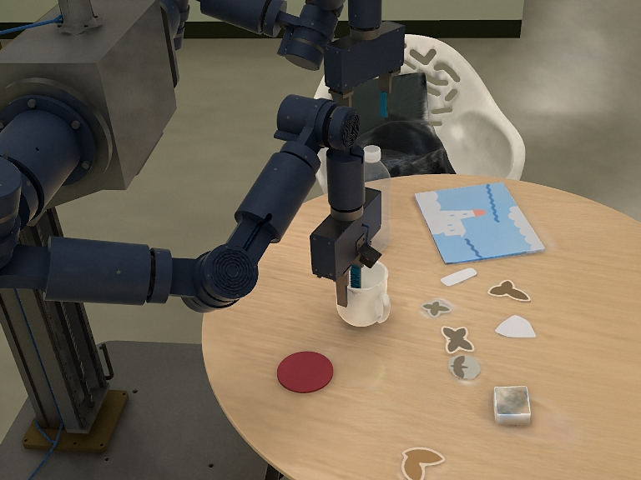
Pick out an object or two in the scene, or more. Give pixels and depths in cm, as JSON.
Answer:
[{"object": "red coaster", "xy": [305, 377], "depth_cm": 122.3}, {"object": "white sticker", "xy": [515, 330], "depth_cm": 129.7}, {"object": "light blue thin booklet", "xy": [468, 215], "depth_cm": 159.4}, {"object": "grey sticker", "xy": [461, 367], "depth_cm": 122.9}, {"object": "brown sticker", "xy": [430, 457], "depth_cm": 108.4}, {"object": "small grey box", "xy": [514, 412], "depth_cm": 112.1}]

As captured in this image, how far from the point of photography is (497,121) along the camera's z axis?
2270mm

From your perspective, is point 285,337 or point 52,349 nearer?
point 285,337

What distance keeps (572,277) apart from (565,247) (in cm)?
9.7

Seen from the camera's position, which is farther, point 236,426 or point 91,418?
point 91,418

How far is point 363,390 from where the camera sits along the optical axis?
47.30 inches

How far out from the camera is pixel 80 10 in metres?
1.12

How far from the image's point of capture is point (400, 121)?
229.2cm

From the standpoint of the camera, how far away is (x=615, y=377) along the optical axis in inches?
47.19

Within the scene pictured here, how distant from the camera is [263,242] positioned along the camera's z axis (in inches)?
39.77

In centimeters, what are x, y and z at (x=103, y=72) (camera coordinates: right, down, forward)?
(-30.1, -23.3, 104.0)

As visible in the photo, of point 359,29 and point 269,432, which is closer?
point 269,432

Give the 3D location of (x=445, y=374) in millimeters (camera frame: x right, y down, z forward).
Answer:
(203, 219, 1222)

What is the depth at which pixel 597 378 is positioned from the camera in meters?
1.20

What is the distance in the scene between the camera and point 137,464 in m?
1.58

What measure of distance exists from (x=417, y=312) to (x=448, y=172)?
87.4 centimetres

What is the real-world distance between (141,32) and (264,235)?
1.372ft

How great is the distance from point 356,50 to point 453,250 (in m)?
0.46
